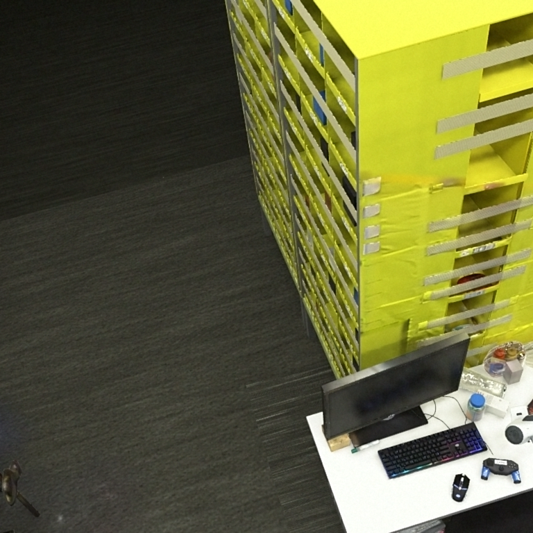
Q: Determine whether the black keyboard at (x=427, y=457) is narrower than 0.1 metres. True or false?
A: false
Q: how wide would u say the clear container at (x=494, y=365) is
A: 0.16 metres
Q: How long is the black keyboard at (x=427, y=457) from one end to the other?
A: 0.44 metres
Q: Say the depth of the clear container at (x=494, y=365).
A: 2.96 metres
